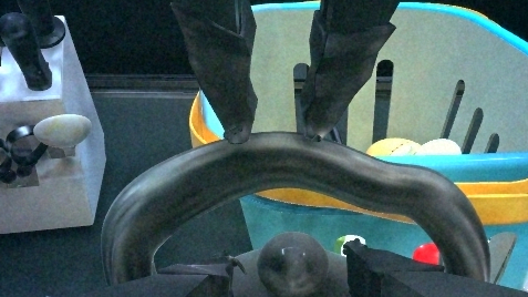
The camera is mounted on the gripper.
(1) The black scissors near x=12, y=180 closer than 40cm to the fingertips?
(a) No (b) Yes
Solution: b
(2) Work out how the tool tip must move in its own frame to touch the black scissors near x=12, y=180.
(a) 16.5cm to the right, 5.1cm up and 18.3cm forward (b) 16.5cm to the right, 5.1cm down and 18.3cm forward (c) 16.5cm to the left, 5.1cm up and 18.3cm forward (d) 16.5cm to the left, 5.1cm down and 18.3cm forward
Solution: d
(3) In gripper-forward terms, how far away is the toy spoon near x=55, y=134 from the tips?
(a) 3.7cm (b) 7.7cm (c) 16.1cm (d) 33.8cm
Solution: c
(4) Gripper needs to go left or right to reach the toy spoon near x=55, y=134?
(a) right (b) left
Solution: b
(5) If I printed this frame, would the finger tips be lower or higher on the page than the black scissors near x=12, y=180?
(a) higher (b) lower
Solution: b
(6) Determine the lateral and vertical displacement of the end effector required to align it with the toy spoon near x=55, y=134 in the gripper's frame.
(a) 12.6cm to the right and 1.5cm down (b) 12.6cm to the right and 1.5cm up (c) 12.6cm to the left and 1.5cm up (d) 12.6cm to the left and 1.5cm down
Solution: d
